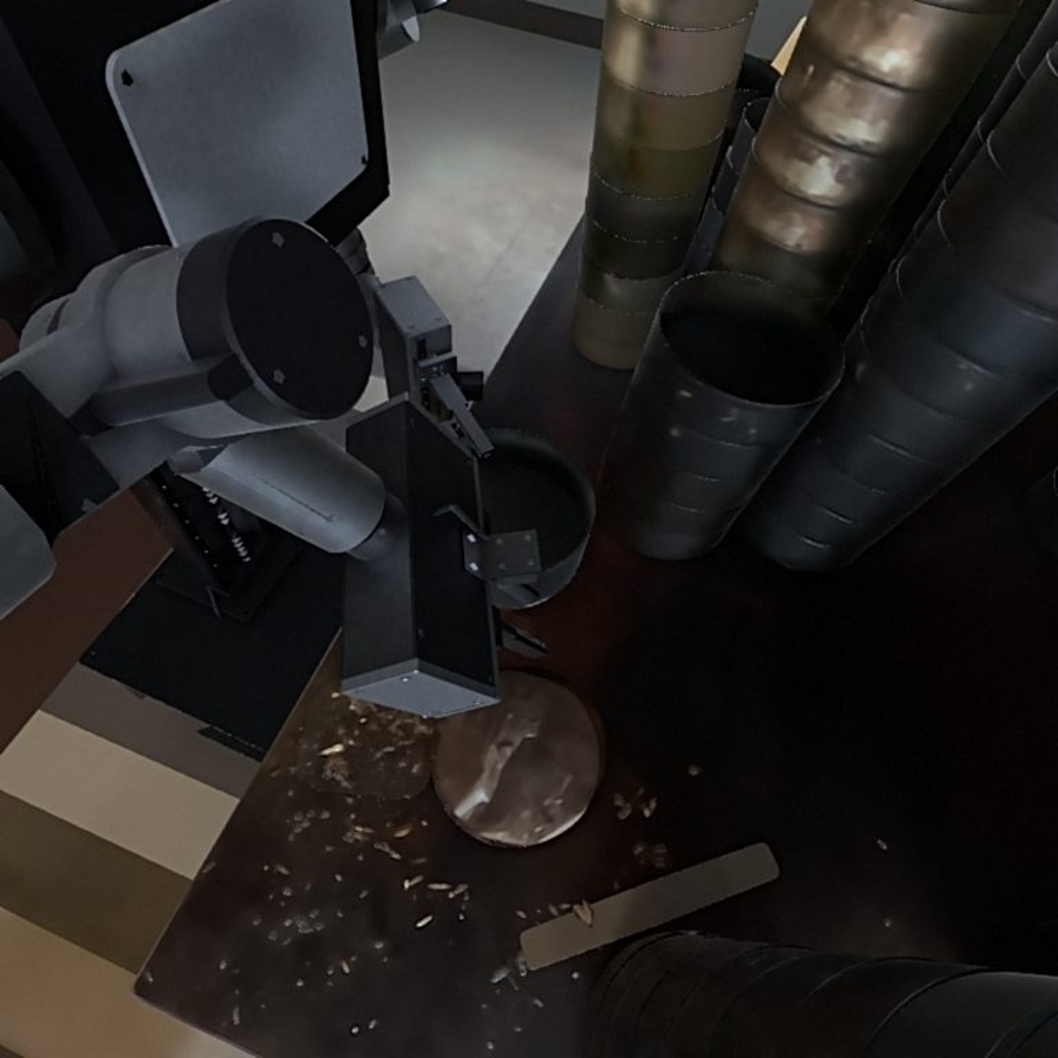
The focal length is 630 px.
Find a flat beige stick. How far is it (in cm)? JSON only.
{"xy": [703, 885], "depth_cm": 52.6}
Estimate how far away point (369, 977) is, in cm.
47.5
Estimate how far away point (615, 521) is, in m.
0.690
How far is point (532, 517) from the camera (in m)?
0.575
